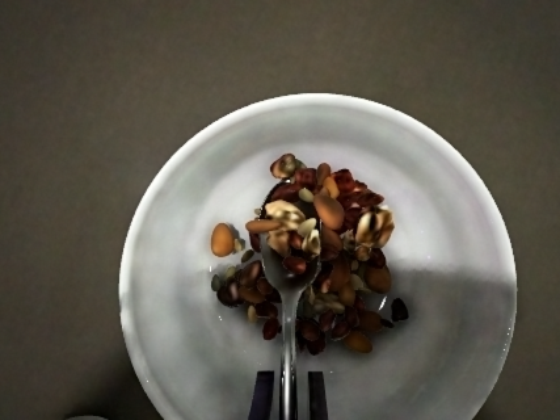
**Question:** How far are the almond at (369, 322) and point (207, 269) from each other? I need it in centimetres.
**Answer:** 10.0 centimetres.

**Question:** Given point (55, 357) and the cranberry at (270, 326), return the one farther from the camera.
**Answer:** Point (55, 357).

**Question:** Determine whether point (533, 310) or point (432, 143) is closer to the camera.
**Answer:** Point (432, 143).

